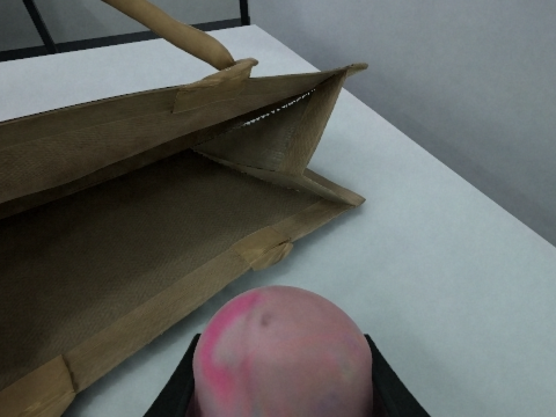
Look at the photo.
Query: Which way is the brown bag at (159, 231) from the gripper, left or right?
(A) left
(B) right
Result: A
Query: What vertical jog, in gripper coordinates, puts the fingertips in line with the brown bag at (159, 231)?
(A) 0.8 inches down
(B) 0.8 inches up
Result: A
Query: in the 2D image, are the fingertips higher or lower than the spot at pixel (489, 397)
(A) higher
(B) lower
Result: A
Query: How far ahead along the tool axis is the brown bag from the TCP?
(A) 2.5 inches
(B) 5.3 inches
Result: B
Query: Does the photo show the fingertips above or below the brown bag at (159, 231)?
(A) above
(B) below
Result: B
